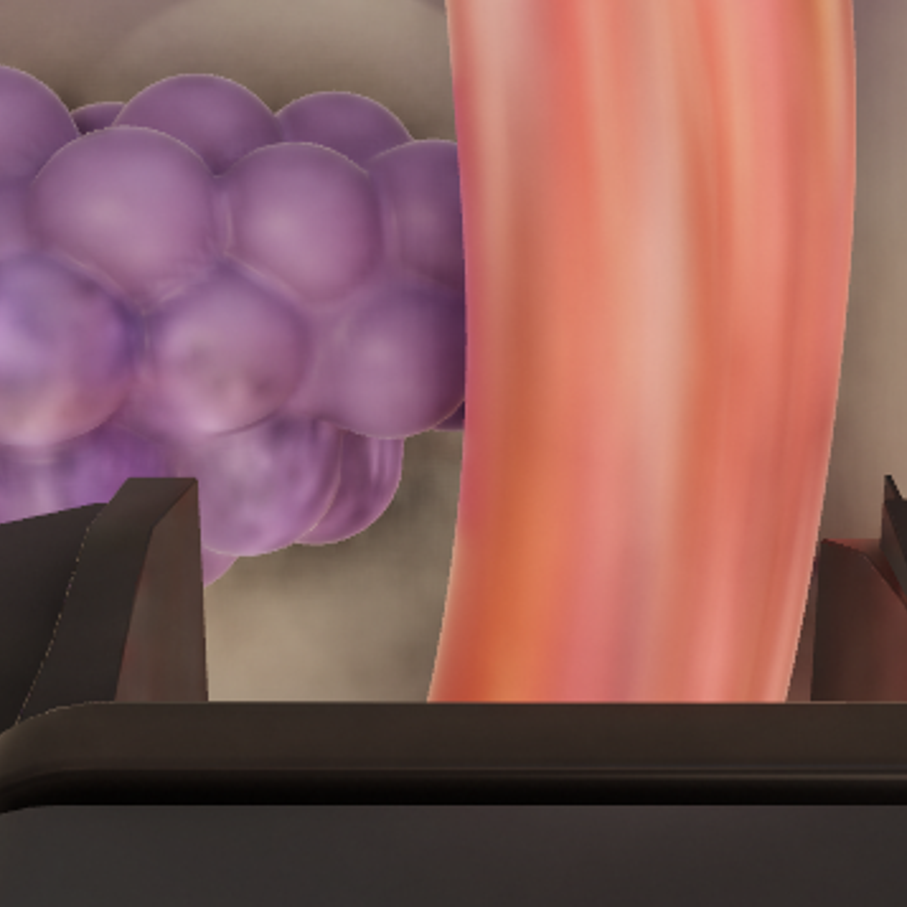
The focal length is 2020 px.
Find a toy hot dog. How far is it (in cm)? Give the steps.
Pixel: (692, 247)
Edges: (457, 160), (856, 160)
Size in pixels = 856 - 457 = 399 px
Actual size ≈ 2.6 cm
Depth = focal length * actual size / size in pixels = 2020 * 2.6 / 399 = 13.2 cm
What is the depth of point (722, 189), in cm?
12.4
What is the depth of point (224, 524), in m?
0.151
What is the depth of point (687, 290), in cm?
12.6
